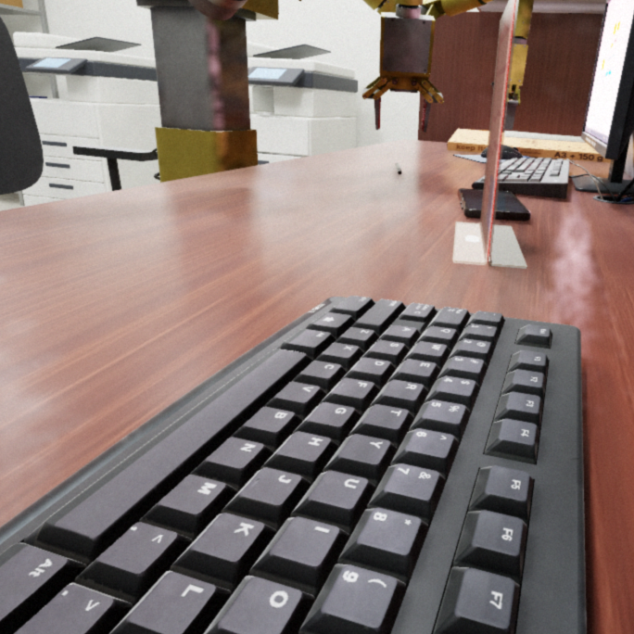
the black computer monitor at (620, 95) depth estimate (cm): 57.2
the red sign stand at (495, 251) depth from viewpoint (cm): 43.4
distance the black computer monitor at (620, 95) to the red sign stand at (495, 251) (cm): 36.0
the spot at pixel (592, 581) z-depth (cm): 14.0
